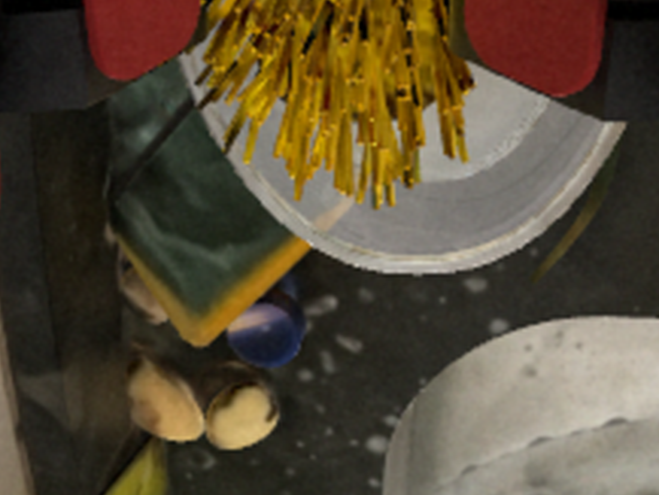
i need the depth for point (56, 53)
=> 0.123 m.
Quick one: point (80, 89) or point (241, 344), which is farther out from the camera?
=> Point (241, 344).
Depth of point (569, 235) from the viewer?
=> 0.323 m.
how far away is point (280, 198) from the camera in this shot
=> 0.251 m.
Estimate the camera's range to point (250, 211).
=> 0.327 m.
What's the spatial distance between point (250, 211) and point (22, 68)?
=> 0.205 m.
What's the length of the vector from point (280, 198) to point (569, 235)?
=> 0.136 m.
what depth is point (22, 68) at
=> 0.124 m.
